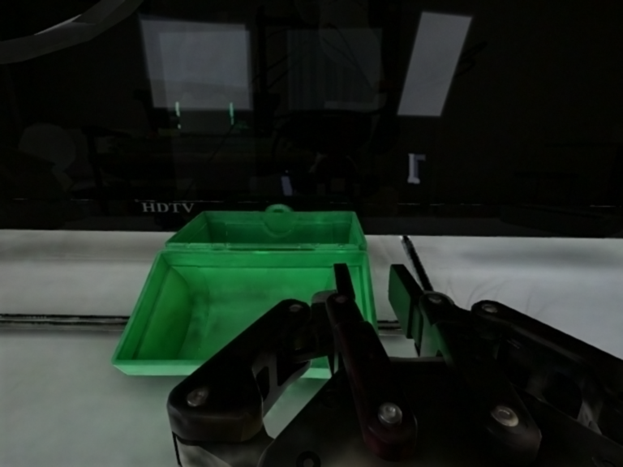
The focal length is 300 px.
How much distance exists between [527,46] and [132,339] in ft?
1.126

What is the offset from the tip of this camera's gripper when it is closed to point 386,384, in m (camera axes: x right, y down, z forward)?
(-0.013, 0.011, -0.093)

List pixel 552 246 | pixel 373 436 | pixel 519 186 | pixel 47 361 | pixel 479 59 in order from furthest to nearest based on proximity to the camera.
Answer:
pixel 552 246 → pixel 519 186 → pixel 479 59 → pixel 47 361 → pixel 373 436

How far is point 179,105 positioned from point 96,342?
0.192m

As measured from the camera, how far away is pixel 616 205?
0.274m

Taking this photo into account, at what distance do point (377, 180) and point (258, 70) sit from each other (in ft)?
0.446

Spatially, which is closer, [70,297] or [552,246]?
[70,297]

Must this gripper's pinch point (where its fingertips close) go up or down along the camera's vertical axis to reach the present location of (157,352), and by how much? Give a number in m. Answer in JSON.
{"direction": "down", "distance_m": 0.044}

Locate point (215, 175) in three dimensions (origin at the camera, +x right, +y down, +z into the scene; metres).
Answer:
(-0.087, -0.052, 0.275)

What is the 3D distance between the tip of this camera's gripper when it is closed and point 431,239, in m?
0.240

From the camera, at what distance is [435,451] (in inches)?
2.56

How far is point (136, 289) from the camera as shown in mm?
270

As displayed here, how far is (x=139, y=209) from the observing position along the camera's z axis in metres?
0.286

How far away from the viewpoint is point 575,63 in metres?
0.240

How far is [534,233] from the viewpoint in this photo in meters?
0.283

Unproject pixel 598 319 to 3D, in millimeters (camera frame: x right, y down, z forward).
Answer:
(216, 64, 229)

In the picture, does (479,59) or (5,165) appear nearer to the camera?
(479,59)

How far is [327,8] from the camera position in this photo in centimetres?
23.3

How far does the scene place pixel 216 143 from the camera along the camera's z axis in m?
0.267

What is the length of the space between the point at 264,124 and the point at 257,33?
6.7 cm

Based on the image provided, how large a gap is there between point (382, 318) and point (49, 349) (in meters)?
0.229

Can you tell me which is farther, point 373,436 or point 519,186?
point 519,186

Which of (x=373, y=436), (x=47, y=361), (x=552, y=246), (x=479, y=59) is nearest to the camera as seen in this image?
(x=373, y=436)

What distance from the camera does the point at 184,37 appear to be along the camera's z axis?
0.242m

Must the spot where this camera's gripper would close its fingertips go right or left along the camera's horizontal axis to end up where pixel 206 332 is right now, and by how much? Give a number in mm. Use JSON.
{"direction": "left", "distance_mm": 100}

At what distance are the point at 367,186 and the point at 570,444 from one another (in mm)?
227

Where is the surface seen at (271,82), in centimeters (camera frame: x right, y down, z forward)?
(-3.3, -12.4, 25.0)
